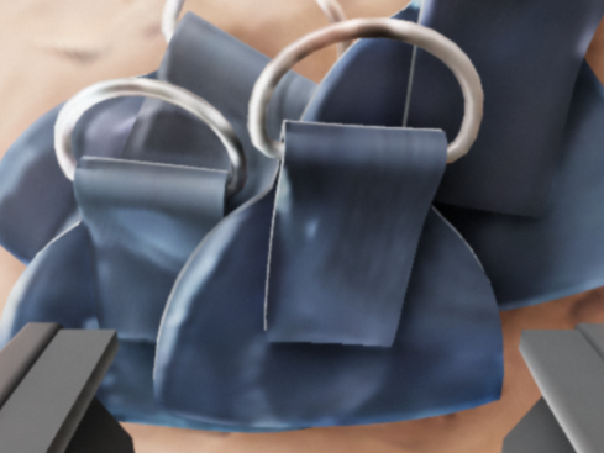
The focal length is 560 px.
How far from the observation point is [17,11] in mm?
76

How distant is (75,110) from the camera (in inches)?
2.62

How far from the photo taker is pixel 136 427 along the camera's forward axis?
0.102 m

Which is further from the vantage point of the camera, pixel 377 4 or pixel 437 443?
pixel 437 443

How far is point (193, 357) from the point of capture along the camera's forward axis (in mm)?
78

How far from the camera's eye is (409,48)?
0.068m

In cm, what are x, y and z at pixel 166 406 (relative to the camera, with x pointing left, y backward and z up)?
(1.9, -8.1, -2.6)

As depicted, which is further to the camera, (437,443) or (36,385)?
(437,443)

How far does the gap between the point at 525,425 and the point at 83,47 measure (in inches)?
3.18

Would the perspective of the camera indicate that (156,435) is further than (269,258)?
Yes

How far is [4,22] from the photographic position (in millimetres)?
77

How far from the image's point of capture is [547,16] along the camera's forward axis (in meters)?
0.064

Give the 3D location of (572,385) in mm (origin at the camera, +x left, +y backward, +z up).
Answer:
(-31, -64, -18)

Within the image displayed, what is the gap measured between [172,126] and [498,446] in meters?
0.075

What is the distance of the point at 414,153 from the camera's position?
0.210ft

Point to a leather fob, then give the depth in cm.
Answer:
(382, 341), 7.8 cm

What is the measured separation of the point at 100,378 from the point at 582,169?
6.7 centimetres
